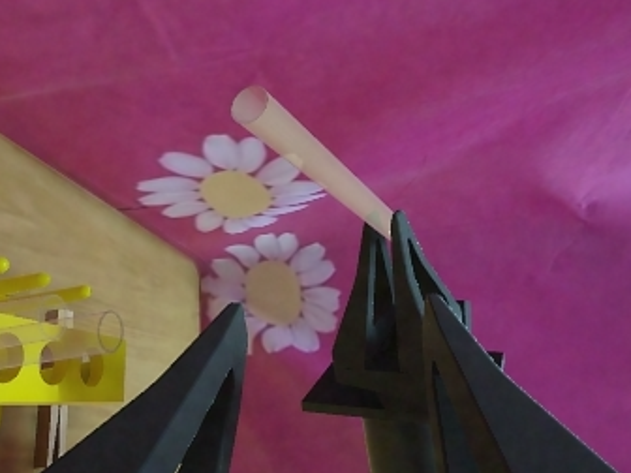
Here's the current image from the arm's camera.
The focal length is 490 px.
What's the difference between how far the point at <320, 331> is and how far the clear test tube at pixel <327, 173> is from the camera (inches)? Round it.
17 inches
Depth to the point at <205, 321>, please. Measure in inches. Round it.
27 inches
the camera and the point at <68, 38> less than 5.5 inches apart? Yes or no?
No
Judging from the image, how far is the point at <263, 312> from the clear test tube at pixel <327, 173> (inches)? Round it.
19 inches
